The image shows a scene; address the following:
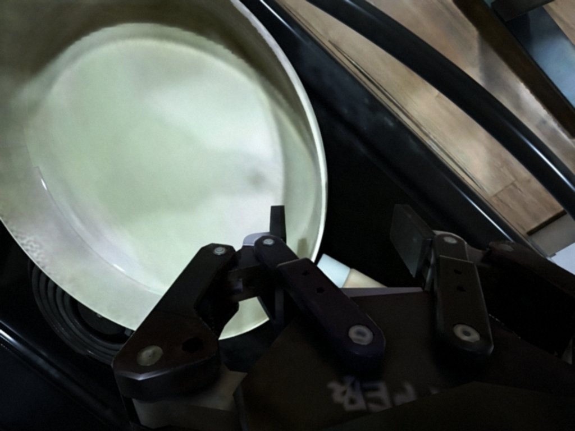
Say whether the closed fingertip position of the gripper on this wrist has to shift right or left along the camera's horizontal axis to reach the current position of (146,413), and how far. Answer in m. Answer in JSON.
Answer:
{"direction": "left", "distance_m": 0.060}

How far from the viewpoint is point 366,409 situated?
62 mm

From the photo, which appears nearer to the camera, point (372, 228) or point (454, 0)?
point (372, 228)

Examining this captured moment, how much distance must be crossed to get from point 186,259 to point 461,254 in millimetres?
247

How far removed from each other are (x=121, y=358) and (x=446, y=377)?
7.3 cm

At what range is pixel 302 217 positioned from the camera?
244 mm

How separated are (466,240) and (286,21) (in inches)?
8.16

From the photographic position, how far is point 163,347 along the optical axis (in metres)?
0.073

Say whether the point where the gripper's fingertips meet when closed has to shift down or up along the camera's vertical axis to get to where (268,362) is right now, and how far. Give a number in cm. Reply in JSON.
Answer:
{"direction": "down", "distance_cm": 3.4}

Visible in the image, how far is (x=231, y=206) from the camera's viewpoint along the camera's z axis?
0.261m

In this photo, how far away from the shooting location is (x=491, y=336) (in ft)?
0.235

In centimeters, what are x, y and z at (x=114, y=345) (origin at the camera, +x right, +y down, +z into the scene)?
(-21.9, 16.5, 39.0)

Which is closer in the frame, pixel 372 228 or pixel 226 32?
pixel 226 32

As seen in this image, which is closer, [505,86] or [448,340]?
[448,340]

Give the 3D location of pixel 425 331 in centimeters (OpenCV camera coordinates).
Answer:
(3.6, 3.1, 8.1)

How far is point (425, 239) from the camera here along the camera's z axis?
12.9cm

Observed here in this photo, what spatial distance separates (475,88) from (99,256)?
1.253ft

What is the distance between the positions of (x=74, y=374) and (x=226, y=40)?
0.513 m

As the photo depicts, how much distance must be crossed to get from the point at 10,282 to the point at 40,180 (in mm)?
224

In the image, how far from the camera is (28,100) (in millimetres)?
259

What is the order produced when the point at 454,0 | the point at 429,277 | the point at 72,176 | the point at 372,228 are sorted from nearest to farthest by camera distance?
the point at 429,277, the point at 372,228, the point at 72,176, the point at 454,0

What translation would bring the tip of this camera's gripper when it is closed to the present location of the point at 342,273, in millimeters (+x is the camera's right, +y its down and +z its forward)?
(10, 38, 42)

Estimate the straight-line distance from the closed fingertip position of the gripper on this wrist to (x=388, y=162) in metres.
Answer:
0.084

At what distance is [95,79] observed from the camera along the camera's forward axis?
244mm

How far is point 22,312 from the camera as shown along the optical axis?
43.4 centimetres

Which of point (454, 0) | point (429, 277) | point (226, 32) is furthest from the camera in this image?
point (454, 0)

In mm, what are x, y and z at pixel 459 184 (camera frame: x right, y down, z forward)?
(123, -22, 219)
